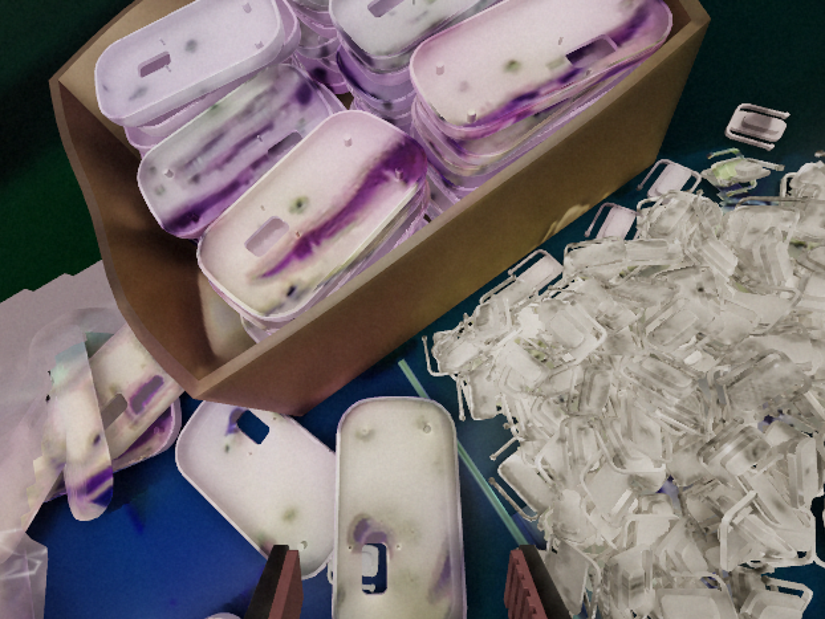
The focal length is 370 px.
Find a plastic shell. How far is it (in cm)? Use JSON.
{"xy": [329, 216], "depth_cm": 13.8}
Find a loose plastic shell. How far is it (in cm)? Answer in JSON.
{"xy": [409, 505], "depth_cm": 14.7}
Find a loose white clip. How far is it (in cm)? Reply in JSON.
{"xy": [674, 172], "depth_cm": 16.5}
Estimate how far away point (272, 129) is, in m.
0.165
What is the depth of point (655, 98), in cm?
13.9
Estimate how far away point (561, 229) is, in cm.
17.3
